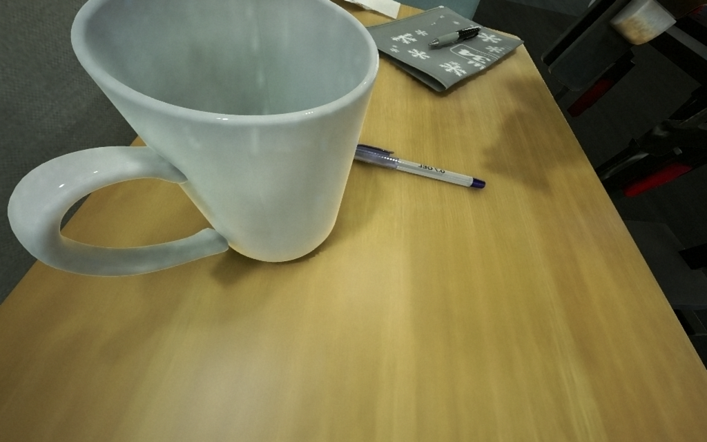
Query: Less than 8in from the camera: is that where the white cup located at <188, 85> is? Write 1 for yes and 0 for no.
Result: 1
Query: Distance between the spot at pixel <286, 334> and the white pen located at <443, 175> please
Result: 7.4in
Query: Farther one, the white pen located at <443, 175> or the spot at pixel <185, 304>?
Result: the white pen located at <443, 175>
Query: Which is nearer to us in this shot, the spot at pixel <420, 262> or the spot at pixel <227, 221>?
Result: the spot at pixel <227, 221>
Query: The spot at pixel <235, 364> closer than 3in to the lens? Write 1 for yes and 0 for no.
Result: 0
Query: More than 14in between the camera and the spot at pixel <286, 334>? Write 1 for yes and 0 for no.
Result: 0
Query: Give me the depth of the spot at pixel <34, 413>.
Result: 4.3in
